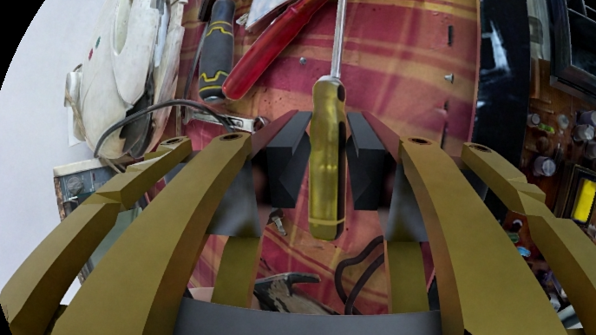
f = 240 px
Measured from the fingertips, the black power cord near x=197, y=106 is 16.9 cm away.
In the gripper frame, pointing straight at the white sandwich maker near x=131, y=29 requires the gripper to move up.
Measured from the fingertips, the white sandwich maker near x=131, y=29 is 27.4 cm away.
